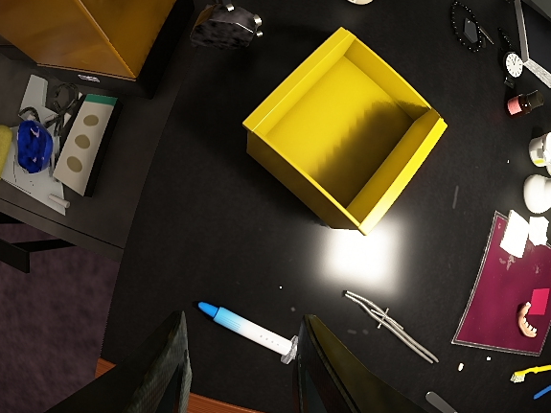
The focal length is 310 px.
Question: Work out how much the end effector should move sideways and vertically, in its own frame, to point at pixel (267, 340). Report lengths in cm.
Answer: right 2.2, down 14.5

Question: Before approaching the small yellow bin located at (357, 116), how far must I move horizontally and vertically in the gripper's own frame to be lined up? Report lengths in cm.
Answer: right 11.3, up 3.8

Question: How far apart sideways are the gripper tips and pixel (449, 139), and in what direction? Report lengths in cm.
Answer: right 23.0

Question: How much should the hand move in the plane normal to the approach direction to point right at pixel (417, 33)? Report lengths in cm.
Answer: right 20.9, up 14.7

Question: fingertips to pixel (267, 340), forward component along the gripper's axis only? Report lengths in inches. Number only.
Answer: 4.9

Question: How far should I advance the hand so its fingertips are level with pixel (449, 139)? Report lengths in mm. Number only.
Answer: 231

